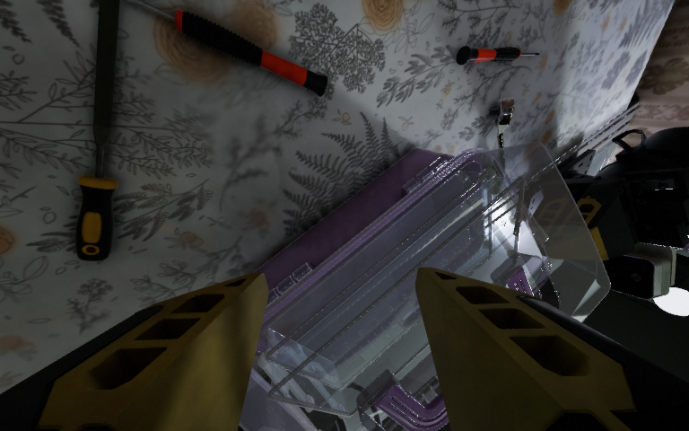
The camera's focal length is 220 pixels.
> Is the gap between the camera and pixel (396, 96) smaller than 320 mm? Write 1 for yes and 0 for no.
1
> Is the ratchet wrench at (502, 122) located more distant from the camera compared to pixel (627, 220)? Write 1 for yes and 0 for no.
1
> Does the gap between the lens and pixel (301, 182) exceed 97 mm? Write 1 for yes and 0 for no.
1
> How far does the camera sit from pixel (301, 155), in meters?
0.198 m
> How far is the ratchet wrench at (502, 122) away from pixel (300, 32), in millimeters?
262 mm
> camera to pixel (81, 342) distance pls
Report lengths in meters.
0.182 m
